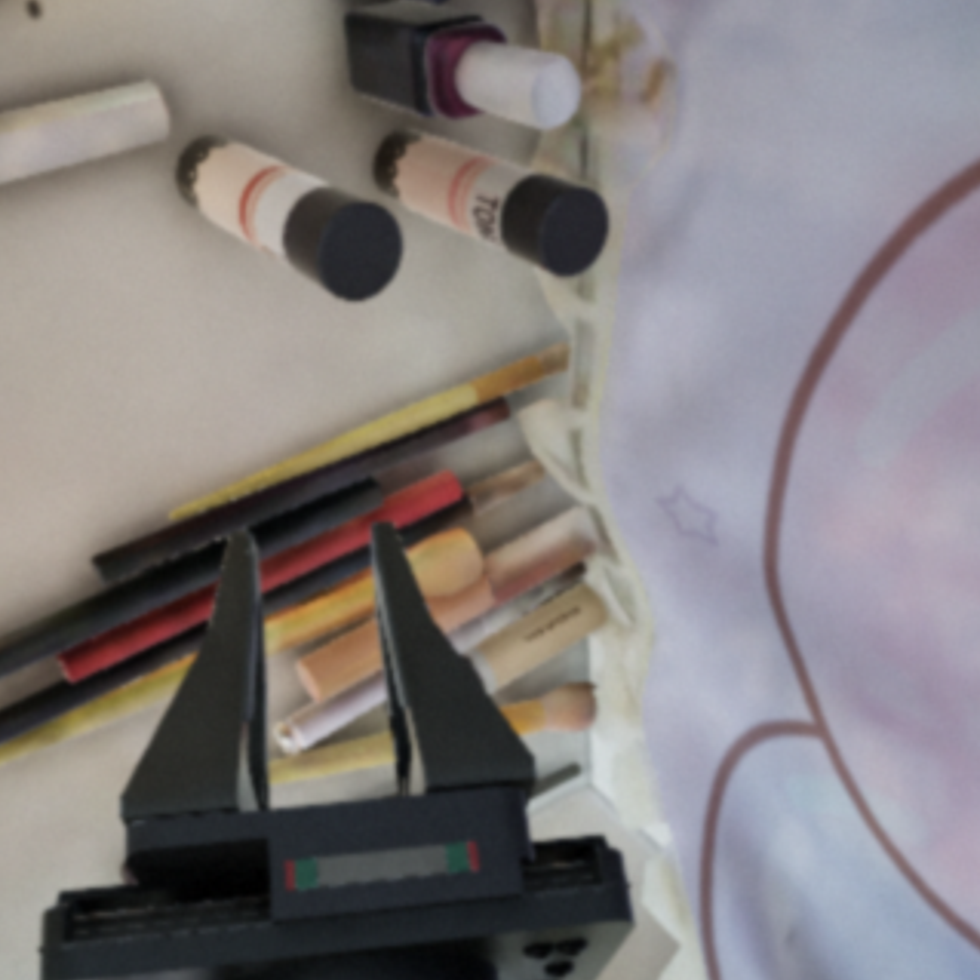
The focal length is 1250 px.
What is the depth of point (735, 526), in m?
0.306
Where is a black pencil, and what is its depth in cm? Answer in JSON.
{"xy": [136, 597], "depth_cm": 33.1}
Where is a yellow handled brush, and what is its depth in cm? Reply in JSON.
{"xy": [576, 705], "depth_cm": 44.2}
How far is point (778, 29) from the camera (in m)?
0.266
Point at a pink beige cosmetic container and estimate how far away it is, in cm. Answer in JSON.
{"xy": [434, 170], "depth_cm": 30.2}
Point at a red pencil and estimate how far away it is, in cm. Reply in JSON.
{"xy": [425, 496], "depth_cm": 37.0}
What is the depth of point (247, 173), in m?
0.271
